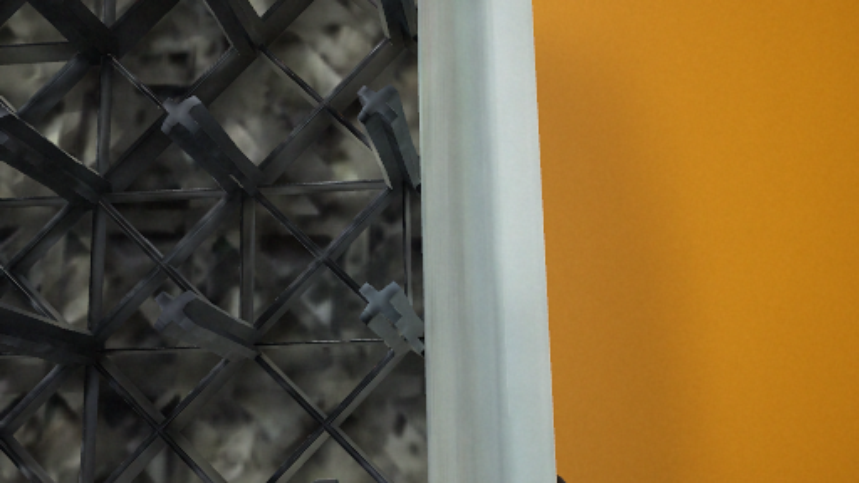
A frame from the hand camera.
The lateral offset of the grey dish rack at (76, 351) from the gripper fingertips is 10.8 cm to the left.
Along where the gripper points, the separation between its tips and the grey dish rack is 17.7 cm.
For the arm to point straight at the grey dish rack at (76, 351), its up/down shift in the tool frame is 9.5 cm down.
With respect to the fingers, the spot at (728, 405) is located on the right.
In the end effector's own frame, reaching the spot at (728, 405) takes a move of 5.0 cm to the right, 1.8 cm down and 4.5 cm forward.
